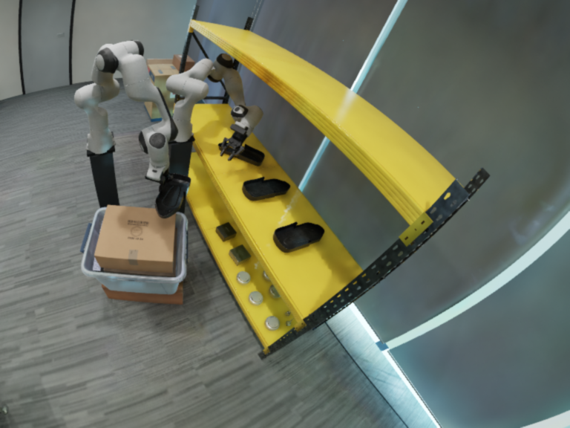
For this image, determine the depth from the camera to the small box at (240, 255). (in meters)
1.69m
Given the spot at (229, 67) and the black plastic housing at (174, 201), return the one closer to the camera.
The black plastic housing at (174, 201)
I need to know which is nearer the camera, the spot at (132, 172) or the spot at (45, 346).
The spot at (45, 346)
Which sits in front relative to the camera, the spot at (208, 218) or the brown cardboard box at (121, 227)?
The brown cardboard box at (121, 227)
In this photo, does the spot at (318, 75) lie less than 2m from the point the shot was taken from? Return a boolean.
True
